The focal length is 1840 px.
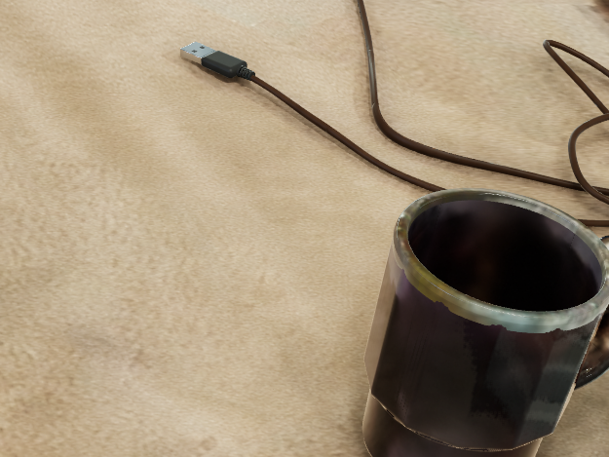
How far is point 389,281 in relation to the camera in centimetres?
61.0

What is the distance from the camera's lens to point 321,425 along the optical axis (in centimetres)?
65.6

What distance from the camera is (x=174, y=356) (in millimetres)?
673

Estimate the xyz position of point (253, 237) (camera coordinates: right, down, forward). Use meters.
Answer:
(-0.021, 0.004, 0.747)

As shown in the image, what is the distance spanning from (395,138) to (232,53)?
0.318 feet

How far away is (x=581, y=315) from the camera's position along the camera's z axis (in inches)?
23.10

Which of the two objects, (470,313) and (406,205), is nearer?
(470,313)

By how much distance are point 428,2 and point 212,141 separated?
20.4 cm

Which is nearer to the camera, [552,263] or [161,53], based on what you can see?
[552,263]

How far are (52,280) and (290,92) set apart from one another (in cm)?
19.7

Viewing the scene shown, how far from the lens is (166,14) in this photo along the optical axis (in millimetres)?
893

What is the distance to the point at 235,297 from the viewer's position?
27.96 inches

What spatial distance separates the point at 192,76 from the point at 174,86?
1.4 cm

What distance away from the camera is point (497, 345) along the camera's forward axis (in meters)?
0.585

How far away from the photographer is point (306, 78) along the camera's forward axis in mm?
867

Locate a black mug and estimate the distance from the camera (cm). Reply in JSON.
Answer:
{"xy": [549, 304], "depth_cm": 64.5}

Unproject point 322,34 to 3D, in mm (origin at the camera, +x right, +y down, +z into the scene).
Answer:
(9, -95, 907)

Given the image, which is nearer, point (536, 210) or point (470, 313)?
point (470, 313)
